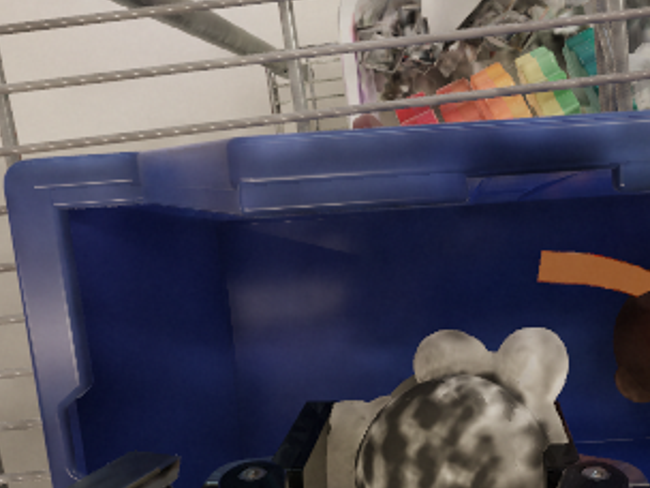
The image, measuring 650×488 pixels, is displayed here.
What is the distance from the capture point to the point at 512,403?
0.431 feet

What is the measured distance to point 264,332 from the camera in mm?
251

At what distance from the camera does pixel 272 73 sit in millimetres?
853

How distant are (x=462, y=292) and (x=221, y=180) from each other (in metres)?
0.141

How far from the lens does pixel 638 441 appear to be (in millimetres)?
229

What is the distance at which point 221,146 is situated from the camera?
0.365ft

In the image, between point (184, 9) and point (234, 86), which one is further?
point (234, 86)

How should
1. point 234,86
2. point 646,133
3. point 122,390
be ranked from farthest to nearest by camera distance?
point 234,86
point 122,390
point 646,133

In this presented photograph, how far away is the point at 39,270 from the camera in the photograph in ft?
0.583

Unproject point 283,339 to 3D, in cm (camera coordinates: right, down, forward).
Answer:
(-1.3, 3.4, 25.0)

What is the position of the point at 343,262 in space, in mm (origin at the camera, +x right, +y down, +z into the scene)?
(7, 6, 241)

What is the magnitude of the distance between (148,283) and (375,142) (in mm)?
125

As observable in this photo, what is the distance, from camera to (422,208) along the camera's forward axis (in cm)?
23.3

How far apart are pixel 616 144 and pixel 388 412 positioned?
75mm

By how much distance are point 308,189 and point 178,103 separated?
3.023 ft

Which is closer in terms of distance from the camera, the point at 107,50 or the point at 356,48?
the point at 356,48

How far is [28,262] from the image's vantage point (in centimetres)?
17.8
